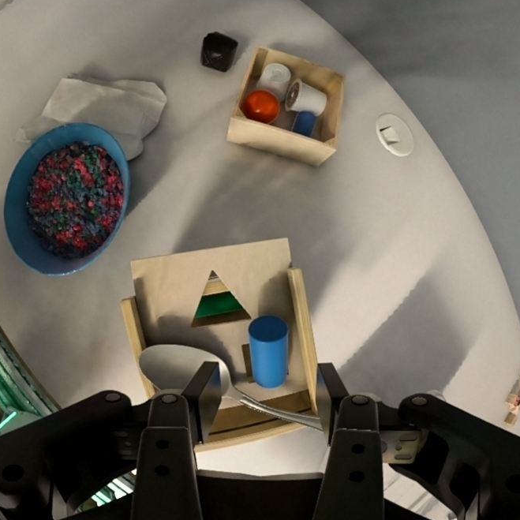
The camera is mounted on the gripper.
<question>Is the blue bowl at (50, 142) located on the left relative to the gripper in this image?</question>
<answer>yes</answer>
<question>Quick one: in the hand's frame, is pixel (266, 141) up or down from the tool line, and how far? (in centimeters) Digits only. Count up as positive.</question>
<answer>20.4</answer>
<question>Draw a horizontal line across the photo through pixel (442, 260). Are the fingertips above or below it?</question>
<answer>below</answer>
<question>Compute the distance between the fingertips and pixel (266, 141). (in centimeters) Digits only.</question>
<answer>29.0</answer>
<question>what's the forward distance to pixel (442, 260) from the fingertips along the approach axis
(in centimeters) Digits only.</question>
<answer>30.1</answer>
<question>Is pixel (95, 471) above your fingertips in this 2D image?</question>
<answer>no</answer>
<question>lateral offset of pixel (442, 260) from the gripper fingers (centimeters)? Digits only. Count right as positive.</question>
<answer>29.7</answer>
